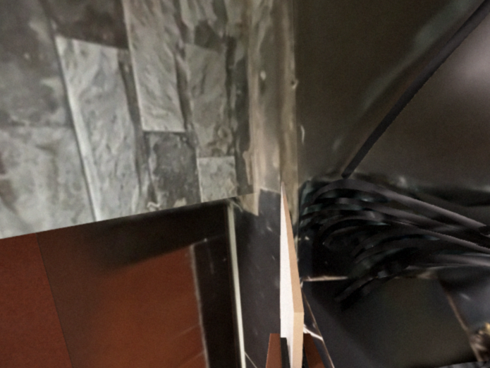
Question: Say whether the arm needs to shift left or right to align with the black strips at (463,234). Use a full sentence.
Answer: From the hand's current position, the black strips at (463,234) is to the right.

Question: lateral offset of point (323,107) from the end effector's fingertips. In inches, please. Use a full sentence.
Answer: Relative to the jaws, the side-to-side position of point (323,107) is 2.4 in to the right.

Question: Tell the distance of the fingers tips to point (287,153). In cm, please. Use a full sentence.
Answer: The straight-line distance between the gripper tips and point (287,153) is 25.6 cm.

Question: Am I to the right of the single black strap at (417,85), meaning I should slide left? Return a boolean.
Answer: False

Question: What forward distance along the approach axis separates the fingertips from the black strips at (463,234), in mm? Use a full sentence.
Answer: In the pointing direction, the distance still to close between the jaws and the black strips at (463,234) is 76 mm.

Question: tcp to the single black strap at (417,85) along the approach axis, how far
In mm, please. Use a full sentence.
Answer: In the gripper's forward direction, the gap from the tips to the single black strap at (417,85) measures 92 mm.

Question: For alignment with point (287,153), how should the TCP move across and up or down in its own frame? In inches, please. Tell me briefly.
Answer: It's 0.6 in to the right and 5.6 in up.

